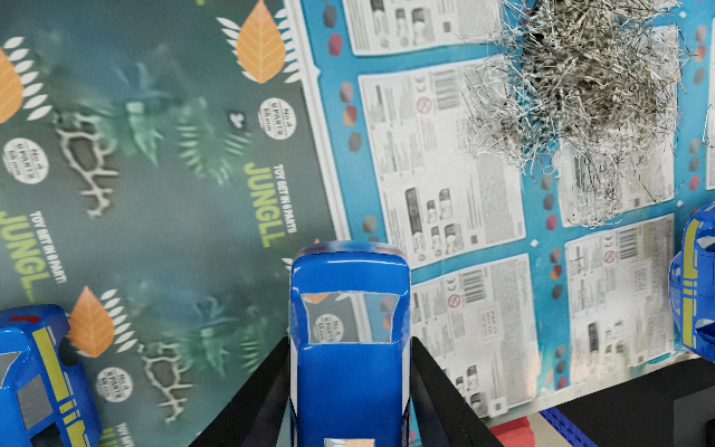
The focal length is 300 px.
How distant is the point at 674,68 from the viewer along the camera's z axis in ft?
0.730

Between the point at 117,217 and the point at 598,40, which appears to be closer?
the point at 117,217

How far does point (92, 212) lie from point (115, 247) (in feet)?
0.078

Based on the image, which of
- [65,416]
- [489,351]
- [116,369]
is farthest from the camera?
[489,351]

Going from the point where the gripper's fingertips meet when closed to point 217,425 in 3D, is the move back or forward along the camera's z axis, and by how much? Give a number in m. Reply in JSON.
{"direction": "back", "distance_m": 0.043}

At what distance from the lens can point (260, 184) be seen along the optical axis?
7.51 inches

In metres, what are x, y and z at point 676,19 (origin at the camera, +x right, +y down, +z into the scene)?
(0.239, -0.153, 0.223)

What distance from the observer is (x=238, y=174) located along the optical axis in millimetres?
188

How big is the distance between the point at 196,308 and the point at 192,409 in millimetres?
73

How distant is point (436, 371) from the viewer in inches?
4.15

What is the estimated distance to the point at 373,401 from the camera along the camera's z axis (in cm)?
9.7

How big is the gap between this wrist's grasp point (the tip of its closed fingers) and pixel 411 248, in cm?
10.0

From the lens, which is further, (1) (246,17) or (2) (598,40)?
(2) (598,40)

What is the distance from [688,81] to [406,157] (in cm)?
23.9

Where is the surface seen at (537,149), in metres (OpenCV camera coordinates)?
(0.131, -0.054, 0.216)

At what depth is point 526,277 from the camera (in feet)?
0.768

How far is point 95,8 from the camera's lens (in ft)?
0.530

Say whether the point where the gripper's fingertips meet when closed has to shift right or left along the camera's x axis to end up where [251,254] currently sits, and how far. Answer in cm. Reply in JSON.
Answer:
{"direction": "left", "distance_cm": 6.5}

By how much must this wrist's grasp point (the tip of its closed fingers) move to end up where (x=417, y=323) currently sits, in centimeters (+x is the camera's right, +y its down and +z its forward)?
(4.9, 2.2, 9.3)

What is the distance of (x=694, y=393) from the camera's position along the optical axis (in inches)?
11.37

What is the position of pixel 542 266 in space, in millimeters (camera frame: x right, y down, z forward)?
(146, 34, 234)

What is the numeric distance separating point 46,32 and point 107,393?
0.216 m

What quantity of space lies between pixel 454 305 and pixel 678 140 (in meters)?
0.228

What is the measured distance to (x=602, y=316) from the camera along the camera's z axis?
0.835 ft

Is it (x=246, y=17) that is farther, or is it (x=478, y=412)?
(x=478, y=412)

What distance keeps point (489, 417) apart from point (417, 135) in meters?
0.240

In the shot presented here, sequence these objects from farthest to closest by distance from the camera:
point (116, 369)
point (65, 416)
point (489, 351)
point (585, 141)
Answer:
point (489, 351) > point (585, 141) > point (116, 369) > point (65, 416)
